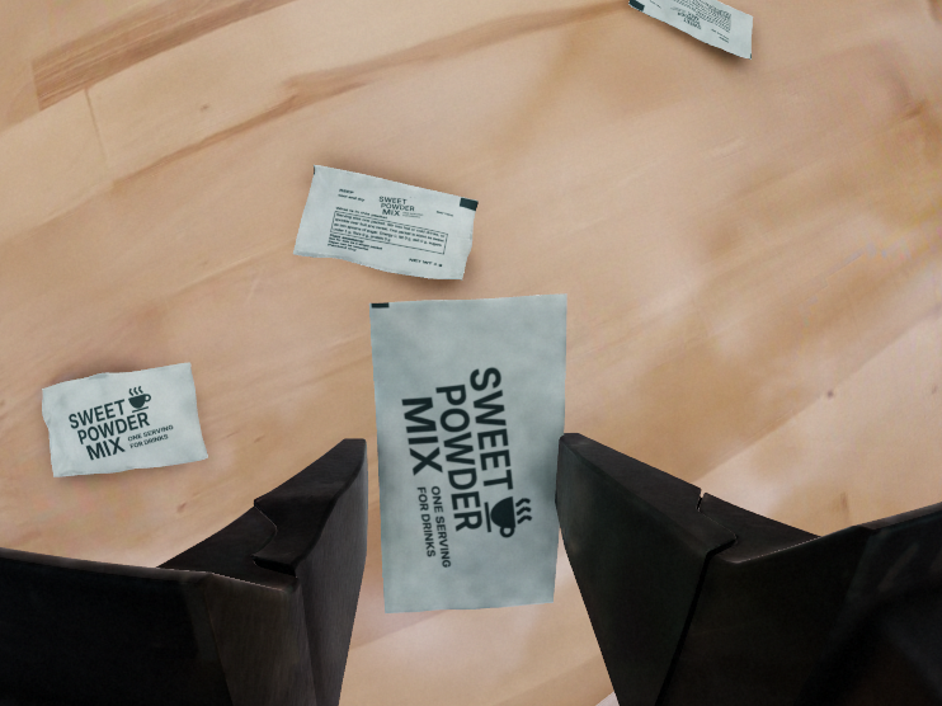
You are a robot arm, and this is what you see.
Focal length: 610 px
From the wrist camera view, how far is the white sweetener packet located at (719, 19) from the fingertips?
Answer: 0.242 metres
